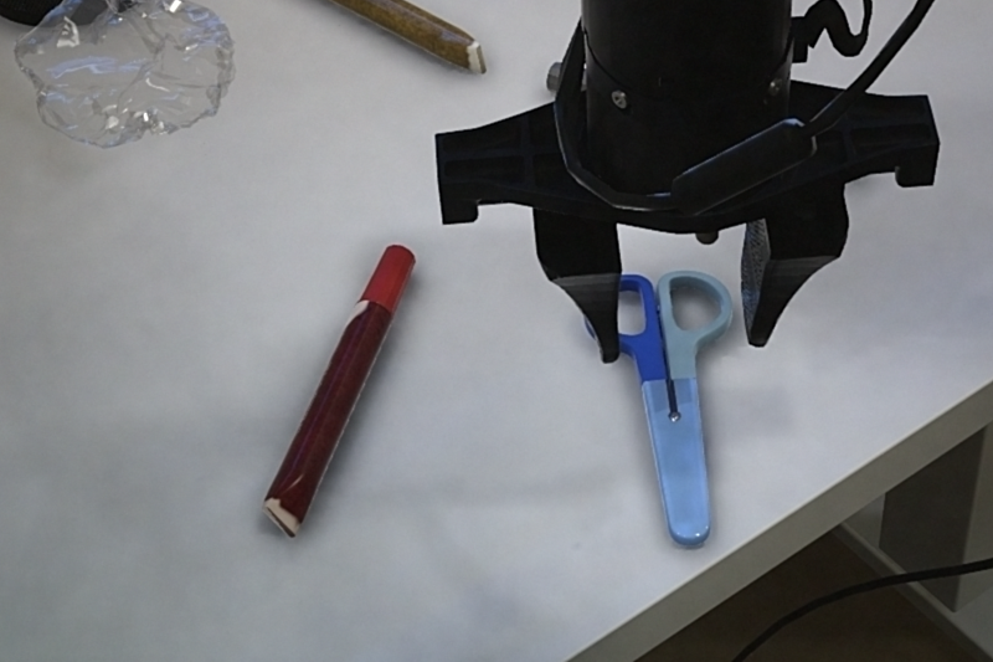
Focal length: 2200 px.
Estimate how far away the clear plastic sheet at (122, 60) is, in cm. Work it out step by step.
Real span ≈ 8.2 cm
Endpoints: (29, 81), (230, 37)
Span in the image = √((230 − 29)² + (81 − 37)²) = 206 px
Distance = focal length × real span / span in the image = 2200 × 8.2 / 206 = 87.6 cm
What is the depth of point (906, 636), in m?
1.606
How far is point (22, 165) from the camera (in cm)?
85.7
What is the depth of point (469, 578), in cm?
71.1
